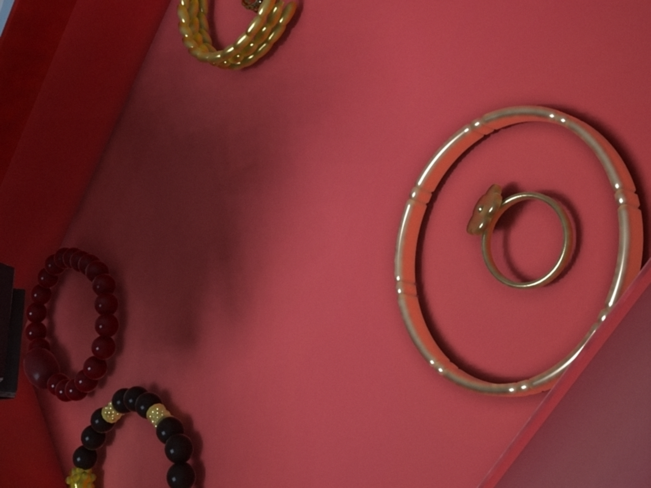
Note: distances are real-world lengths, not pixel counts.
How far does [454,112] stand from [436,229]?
0.027 meters

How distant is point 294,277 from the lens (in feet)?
0.777

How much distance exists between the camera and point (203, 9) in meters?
0.289

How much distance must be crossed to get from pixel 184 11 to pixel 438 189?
0.406 feet

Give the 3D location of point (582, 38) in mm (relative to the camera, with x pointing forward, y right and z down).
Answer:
(178, 51, -41)

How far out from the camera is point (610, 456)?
13.4 cm

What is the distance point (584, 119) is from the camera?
6.89 inches

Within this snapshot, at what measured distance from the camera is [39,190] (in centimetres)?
33.6

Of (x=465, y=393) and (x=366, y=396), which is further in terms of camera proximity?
(x=366, y=396)

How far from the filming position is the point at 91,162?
0.339 m

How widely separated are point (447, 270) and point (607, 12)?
0.204 feet

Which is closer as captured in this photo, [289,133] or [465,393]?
[465,393]

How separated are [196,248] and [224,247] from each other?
16 millimetres

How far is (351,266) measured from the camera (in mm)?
220

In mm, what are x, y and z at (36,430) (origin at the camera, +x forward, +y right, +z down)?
(335, -108, 70)

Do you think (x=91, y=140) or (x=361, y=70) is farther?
(x=91, y=140)

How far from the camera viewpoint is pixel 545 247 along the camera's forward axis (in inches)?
6.97
